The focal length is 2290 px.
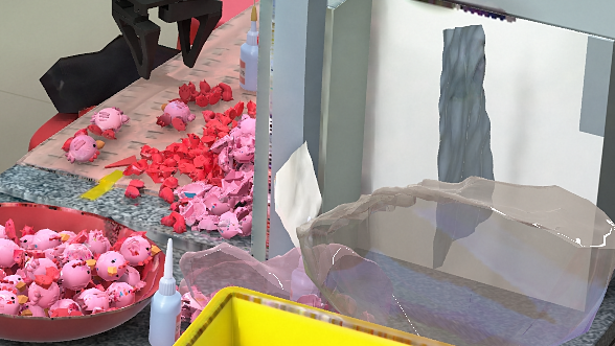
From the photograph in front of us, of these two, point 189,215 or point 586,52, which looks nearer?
point 586,52

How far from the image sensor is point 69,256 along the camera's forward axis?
2142 millimetres

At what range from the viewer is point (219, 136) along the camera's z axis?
2.455 metres

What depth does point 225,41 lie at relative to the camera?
107.64 inches

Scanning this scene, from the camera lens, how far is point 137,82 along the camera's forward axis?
103.03 inches

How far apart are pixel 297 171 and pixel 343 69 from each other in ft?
0.357

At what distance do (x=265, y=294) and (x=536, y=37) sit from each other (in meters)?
0.346

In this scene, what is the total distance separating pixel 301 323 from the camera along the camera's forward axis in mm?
2000

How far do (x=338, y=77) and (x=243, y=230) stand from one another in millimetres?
219

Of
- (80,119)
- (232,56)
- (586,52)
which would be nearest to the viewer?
(586,52)

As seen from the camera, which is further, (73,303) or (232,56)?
(232,56)

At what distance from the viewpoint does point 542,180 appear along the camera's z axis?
2148 mm

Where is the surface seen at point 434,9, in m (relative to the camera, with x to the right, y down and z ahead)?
(0.118, -0.152, 2.139)

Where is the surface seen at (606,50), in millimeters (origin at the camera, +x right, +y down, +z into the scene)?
(269, -110, 2065)

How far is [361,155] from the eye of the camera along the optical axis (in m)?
2.231

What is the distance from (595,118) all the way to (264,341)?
1.209 ft

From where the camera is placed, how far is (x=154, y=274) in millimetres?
2169
